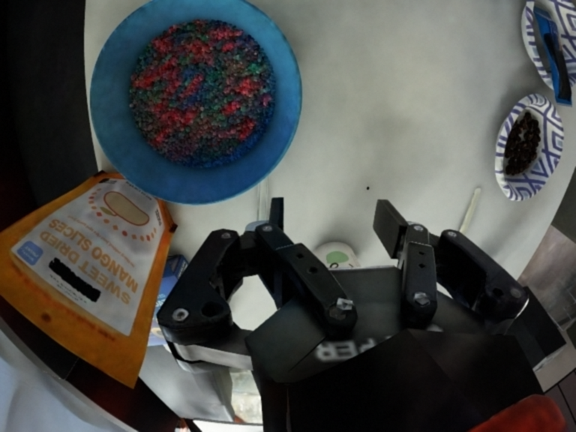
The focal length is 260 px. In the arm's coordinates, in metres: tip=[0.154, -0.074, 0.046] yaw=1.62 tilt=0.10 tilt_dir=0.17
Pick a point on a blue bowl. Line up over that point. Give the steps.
Blue bowl: at (151, 170)
Spot straight below the gripper: (309, 153)
Error right in the picture ~ -0.150 m
Error up in the picture ~ 0.002 m
Picture right, in the arm's axes = (cos(yaw), sin(yaw)) = (cos(1.62), sin(1.62)) = (-0.049, 0.999)
Picture up, in the arm's axes = (-sin(yaw), cos(yaw)) = (-0.999, -0.049)
Move = error right * picture right + error up * picture up = -0.150 * (-0.049, 0.999) + 0.002 * (-0.999, -0.049) = (0.005, -0.150) m
Goal = tip + move = (0.154, -0.074) + (0.005, -0.150) = (0.159, -0.224) m
Distance to move = sqrt(0.005**2 + (-0.150)**2) = 0.150 m
Lined up to begin with (within 0.02 m)? 0.150 >= 0.02, so no
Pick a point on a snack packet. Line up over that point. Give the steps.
Snack packet: at (559, 91)
Spot straight below the gripper: (309, 153)
Error right in the picture ~ 0.299 m
Error up in the picture ~ 0.132 m
Picture right, in the arm's axes = (cos(yaw), sin(yaw)) = (cos(1.62), sin(1.62)) = (-0.049, 0.999)
Picture up, in the arm's axes = (-sin(yaw), cos(yaw)) = (-0.999, -0.049)
Move = error right * picture right + error up * picture up = 0.299 * (-0.049, 0.999) + 0.132 * (-0.999, -0.049) = (-0.147, 0.292) m
Goal = tip + move = (0.154, -0.074) + (-0.147, 0.292) = (0.007, 0.218) m
Distance to move = sqrt((-0.147)**2 + 0.292**2) = 0.327 m
Lined up to begin with (within 0.02 m)? 0.327 >= 0.02, so no
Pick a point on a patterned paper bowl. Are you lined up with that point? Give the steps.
Patterned paper bowl: at (551, 124)
Spot straight below the gripper: (309, 153)
Error right in the picture ~ 0.335 m
Error up in the picture ~ 0.088 m
Picture right, in the arm's axes = (cos(yaw), sin(yaw)) = (cos(1.62), sin(1.62)) = (-0.049, 0.999)
Picture up, in the arm's axes = (-sin(yaw), cos(yaw)) = (-0.999, -0.049)
Move = error right * picture right + error up * picture up = 0.335 * (-0.049, 0.999) + 0.088 * (-0.999, -0.049) = (-0.104, 0.330) m
Goal = tip + move = (0.154, -0.074) + (-0.104, 0.330) = (0.050, 0.256) m
Distance to move = sqrt((-0.104)**2 + 0.330**2) = 0.346 m
Lined up (within 0.02 m)? 0.346 >= 0.02, so no
